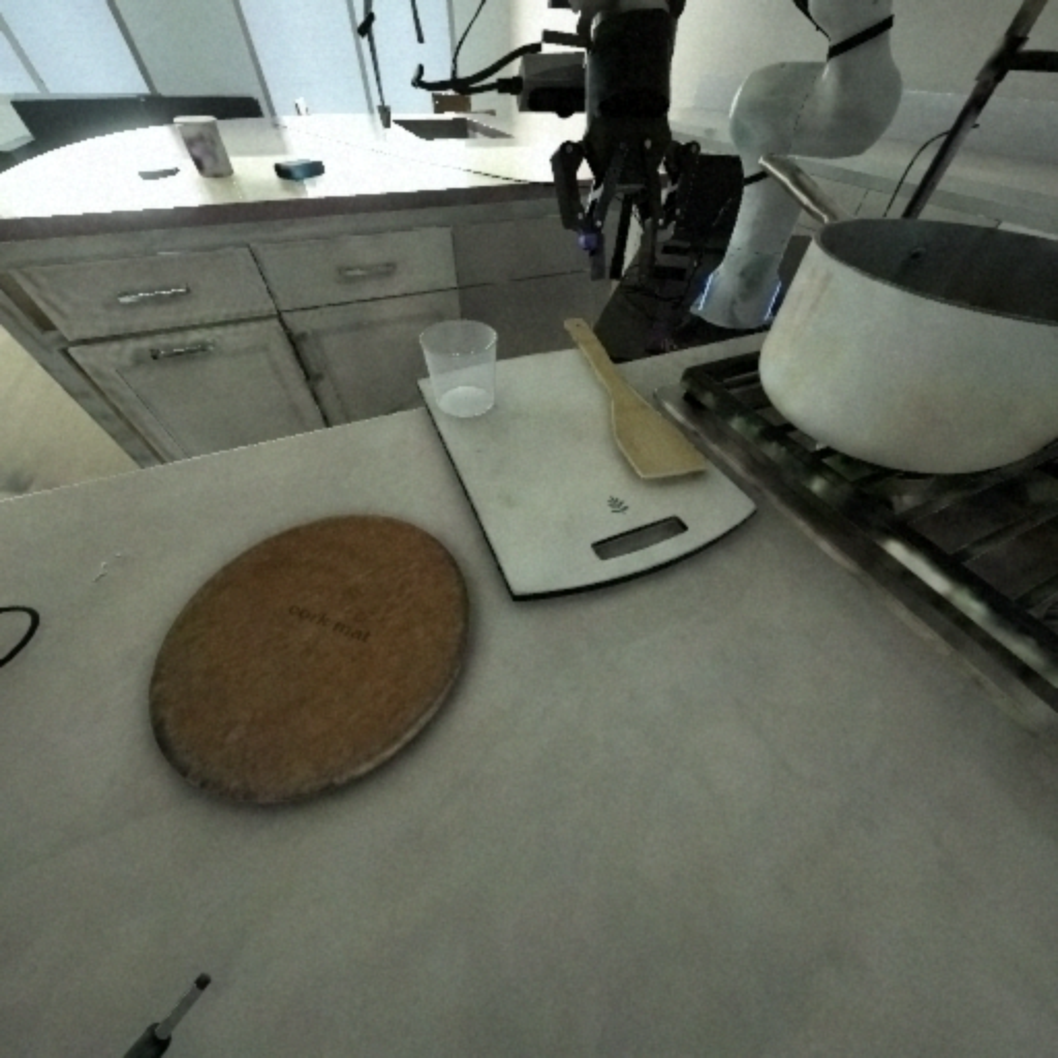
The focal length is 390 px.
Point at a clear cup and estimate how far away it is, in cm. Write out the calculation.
Location: (449, 364)
Edges: (458, 320), (458, 416)
Size in the image = 416 - 320 = 96 px
Actual size ≈ 9.1 cm
Depth = focal length * actual size / size in the image = 390 * 9.1 / 96 = 37.0 cm
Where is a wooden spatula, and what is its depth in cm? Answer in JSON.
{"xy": [662, 457], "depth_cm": 34.1}
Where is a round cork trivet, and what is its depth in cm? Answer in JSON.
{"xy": [317, 713], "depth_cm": 21.3}
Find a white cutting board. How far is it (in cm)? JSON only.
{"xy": [505, 465], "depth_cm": 34.3}
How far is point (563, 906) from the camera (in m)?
0.17
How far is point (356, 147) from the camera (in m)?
1.40
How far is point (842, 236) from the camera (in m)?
0.31
